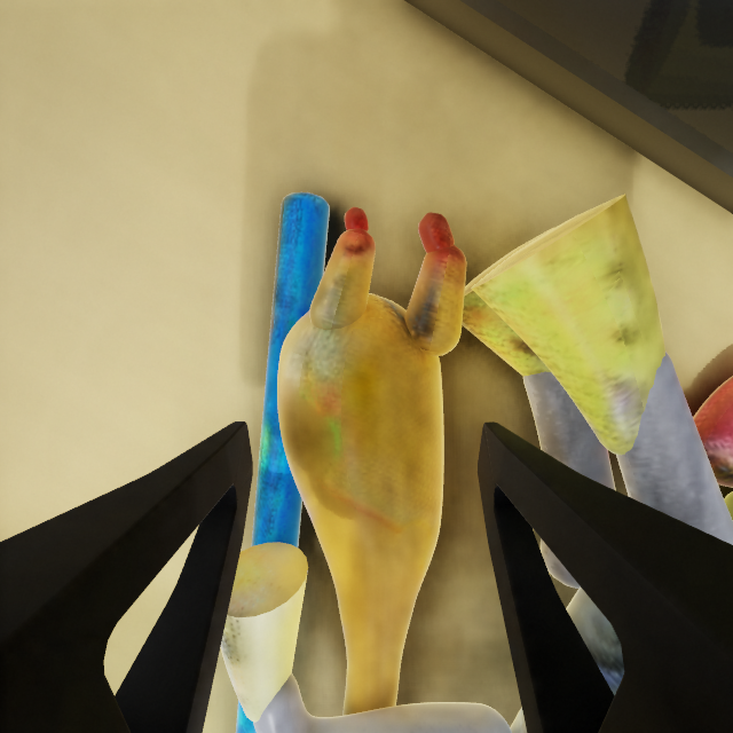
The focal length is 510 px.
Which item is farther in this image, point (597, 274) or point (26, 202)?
point (26, 202)

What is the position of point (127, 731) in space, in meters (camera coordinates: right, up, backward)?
(-0.029, -0.044, -0.062)

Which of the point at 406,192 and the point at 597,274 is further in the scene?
the point at 406,192

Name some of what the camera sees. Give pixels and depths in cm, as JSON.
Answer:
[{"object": "yellow rubber chicken", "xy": [370, 491], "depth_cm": 11.6}]

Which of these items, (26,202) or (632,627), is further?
(26,202)

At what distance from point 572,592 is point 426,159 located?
133 mm

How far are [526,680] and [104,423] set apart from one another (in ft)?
0.432

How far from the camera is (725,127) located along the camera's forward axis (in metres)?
0.092

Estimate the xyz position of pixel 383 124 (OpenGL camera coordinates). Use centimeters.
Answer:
(0.5, 6.8, -14.4)

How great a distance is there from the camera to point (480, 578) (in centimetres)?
15.2

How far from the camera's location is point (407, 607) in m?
0.130

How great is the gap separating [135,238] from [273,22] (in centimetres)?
7.3

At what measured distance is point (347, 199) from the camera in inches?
5.75

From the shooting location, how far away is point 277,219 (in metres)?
0.148

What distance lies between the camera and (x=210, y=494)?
0.088 m

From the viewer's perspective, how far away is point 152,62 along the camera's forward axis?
146 mm

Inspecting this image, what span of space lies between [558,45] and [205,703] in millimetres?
138

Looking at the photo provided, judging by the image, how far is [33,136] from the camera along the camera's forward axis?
150 mm
